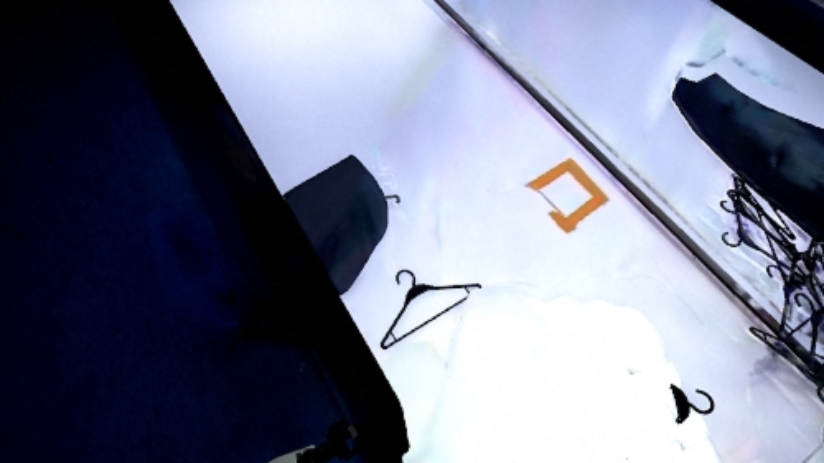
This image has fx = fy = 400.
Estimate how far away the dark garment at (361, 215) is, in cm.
162.0
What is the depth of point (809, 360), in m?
1.414
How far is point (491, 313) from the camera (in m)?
1.442
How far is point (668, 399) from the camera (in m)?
1.233
